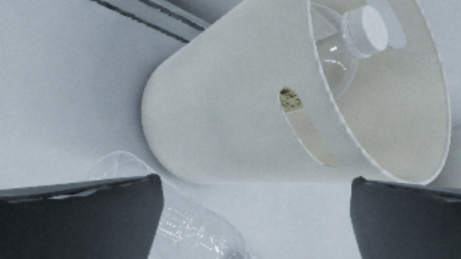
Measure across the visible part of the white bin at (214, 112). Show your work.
Real size ~ 25.3 cm
Edge pixels: (171, 56), (440, 57)
Size in the image = sqrt((440 - 171)**2 + (57 - 56)**2) = 269 px
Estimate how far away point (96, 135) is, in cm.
34.8
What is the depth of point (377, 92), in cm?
36.8
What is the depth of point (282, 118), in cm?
22.9
